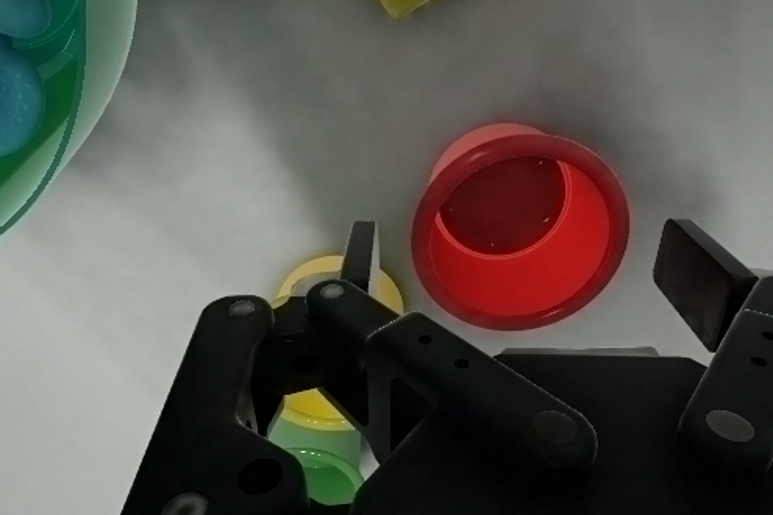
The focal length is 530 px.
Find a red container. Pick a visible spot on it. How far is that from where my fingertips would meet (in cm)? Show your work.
Where the fingertips would meet: pixel (510, 228), depth ≈ 17.1 cm
Red container: pixel (494, 209), depth ≈ 20.3 cm
Forward = object depth − fingertip depth = 20.3 − 17.1 = 3.2 cm
Right of the fingertips ≈ 0.0 cm
Down from the fingertips ≈ -0.9 cm
Straight-line distance = √(forward² + right² + down²) = √(3.2² + 0.0² + (-0.9)²) = 3.3 cm
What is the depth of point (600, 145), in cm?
19.7
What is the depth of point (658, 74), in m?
0.18
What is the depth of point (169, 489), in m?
0.07
